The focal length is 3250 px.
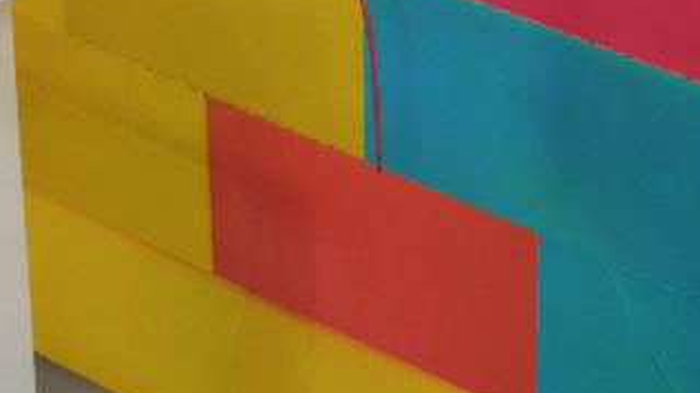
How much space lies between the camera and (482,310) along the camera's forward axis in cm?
218.6

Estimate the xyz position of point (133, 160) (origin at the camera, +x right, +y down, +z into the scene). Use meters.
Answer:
(-0.159, -0.027, 2.386)

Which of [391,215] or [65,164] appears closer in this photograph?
[391,215]

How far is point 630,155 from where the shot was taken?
2.037 metres

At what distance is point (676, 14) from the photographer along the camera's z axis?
77.53 inches

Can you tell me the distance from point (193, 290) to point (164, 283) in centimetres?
3.1

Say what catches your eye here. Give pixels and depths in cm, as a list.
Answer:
- block (599, 135): 204.9 cm

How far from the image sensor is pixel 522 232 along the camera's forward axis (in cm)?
213.0

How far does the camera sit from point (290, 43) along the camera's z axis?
2.216 m

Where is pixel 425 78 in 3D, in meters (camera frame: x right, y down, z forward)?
(0.049, -0.078, 2.137)

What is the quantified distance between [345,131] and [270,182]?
0.098 m

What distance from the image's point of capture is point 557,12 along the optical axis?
2036 mm

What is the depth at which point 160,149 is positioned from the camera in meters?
2.359

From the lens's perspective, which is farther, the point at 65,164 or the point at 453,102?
the point at 65,164

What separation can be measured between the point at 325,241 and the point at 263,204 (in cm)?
6.0

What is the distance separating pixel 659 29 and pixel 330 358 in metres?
0.446

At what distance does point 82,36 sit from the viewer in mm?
2374
